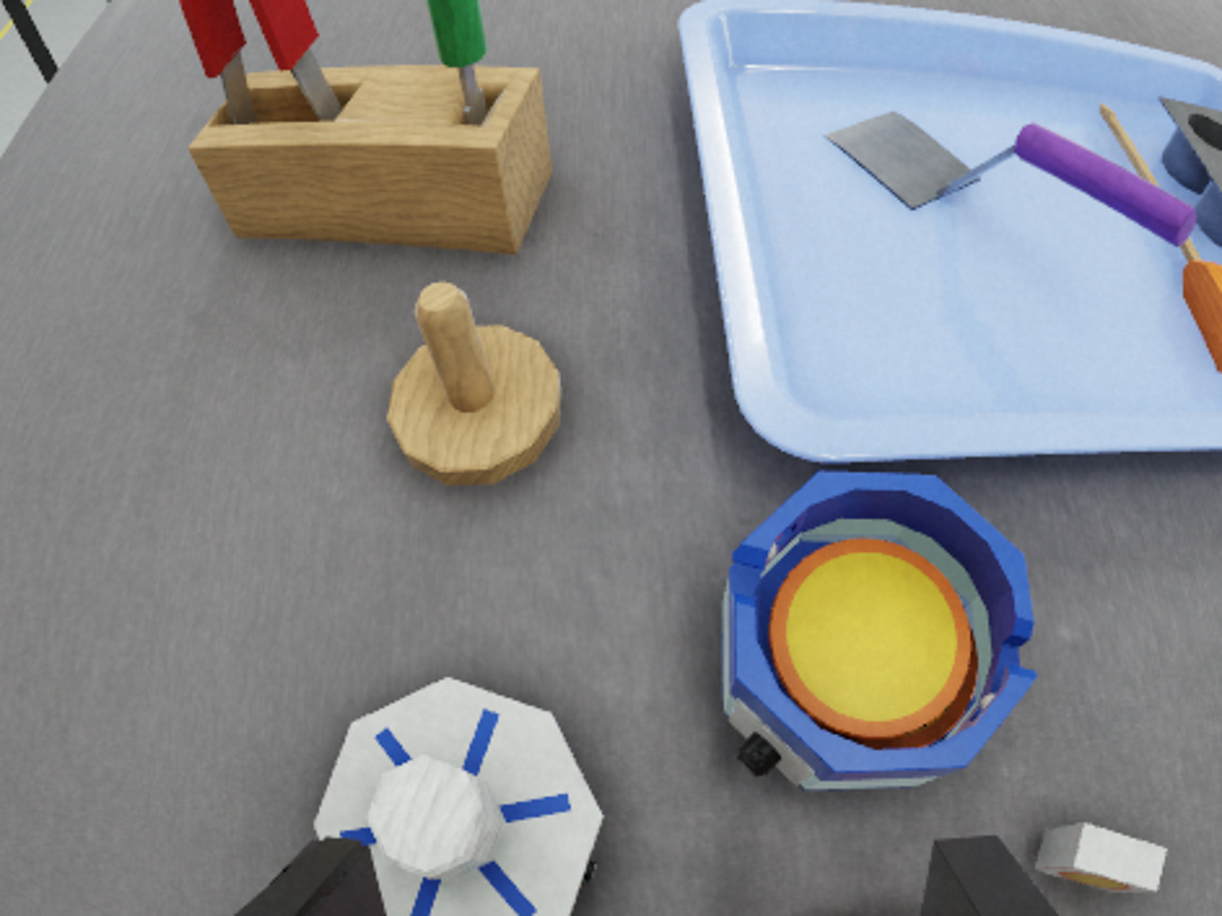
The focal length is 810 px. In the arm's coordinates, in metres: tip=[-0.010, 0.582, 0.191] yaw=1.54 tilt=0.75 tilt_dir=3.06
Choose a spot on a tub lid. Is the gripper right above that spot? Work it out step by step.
Tub lid: pixel (481, 888)
Where the gripper would land: (652, 883)
Gap right in the picture ≈ -0.046 m
Gap up in the picture ≈ -0.002 m
Picture right, in the arm's axes = (cos(yaw), sin(yaw)) = (cos(1.54), sin(1.54)) = (0.031, 1.000)
Picture up, in the arm's axes = (-sin(yaw), cos(yaw)) = (-1.000, 0.031)
Move = gap right × picture right + gap up × picture up = -0.046 × (0.031, 1.000) + (-0.002) × (-1.000, 0.031) = (0.001, -0.046) m
New position = tip + move = (-0.010, 0.582) + (0.001, -0.046) = (-0.009, 0.536) m
Distance to move = √(0.001² + (-0.046)²) = 0.046 m
Lined up (within 0.02 m)? 0.046 ≥ 0.02, so no
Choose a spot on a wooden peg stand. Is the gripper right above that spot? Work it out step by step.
Wooden peg stand: pixel (463, 434)
Where the gripper would land: (652, 883)
Gap right in the picture ≈ -0.063 m
Gap up in the picture ≈ 0.136 m
Picture right, in the arm's axes = (cos(yaw), sin(yaw)) = (cos(1.54), sin(1.54)) = (0.031, 1.000)
Picture up, in the arm's axes = (-sin(yaw), cos(yaw)) = (-1.000, 0.031)
Move = gap right × picture right + gap up × picture up = -0.063 × (0.031, 1.000) + 0.136 × (-1.000, 0.031) = (-0.138, -0.059) m
New position = tip + move = (-0.010, 0.582) + (-0.138, -0.059) = (-0.148, 0.523) m
Distance to move = √((-0.138)² + (-0.059)²) = 0.150 m
Lined up (within 0.02 m)? 0.150 ≥ 0.02, so no
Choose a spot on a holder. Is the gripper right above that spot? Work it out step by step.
Holder: pixel (403, 164)
Where the gripper would land: (652, 883)
Gap right in the picture ≈ -0.095 m
Gap up in the picture ≈ 0.232 m
Picture right, in the arm's axes = (cos(yaw), sin(yaw)) = (cos(1.54), sin(1.54)) = (0.031, 1.000)
Picture up, in the arm's axes = (-sin(yaw), cos(yaw)) = (-1.000, 0.031)
Move = gap right × picture right + gap up × picture up = -0.095 × (0.031, 1.000) + 0.232 × (-1.000, 0.031) = (-0.235, -0.088) m
New position = tip + move = (-0.010, 0.582) + (-0.235, -0.088) = (-0.245, 0.494) m
Distance to move = √((-0.235)² + (-0.088)²) = 0.251 m
Lined up (within 0.02 m)? 0.251 ≥ 0.02, so no
